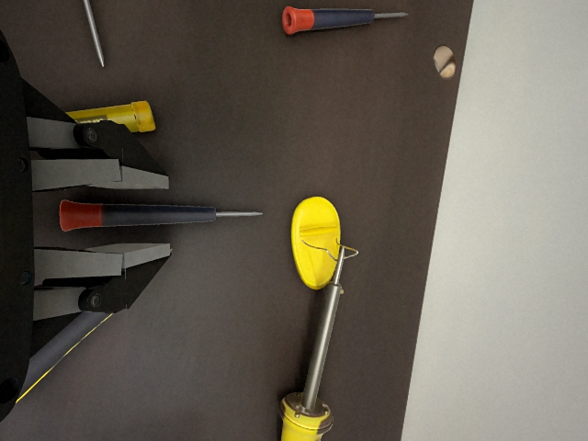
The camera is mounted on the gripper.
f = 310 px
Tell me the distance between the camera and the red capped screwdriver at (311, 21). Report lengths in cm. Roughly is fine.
21
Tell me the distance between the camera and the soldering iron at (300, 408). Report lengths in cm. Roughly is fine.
20
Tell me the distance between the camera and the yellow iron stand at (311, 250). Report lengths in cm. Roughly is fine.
22
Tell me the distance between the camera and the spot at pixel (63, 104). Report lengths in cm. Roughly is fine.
16
